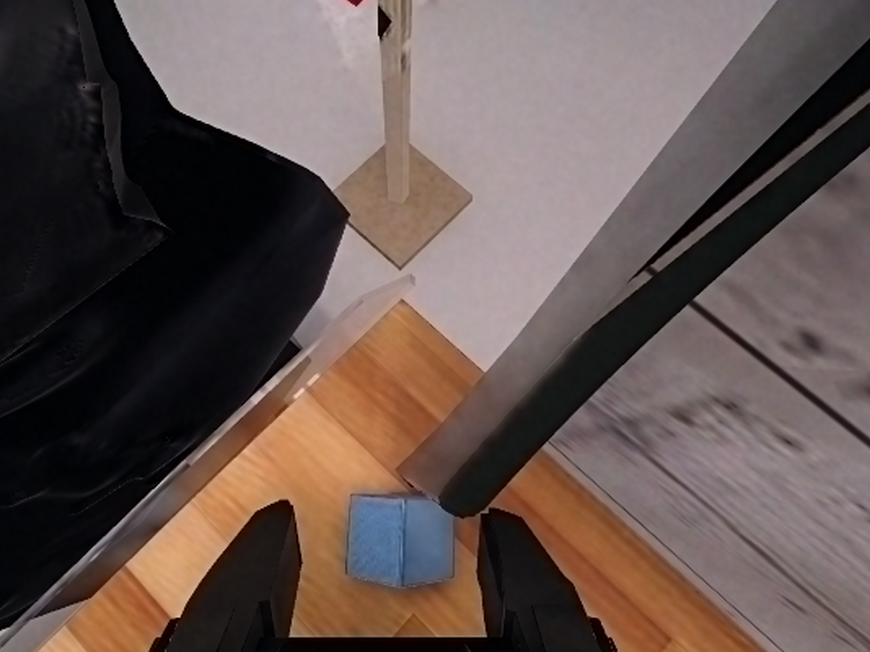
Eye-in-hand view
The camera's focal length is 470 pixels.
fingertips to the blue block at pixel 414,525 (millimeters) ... 22
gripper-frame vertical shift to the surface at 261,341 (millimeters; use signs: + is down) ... 48
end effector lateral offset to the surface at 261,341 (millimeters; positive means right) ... -143
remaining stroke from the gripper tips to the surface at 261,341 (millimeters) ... 343
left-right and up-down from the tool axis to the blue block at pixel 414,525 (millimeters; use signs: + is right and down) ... [7, 10]
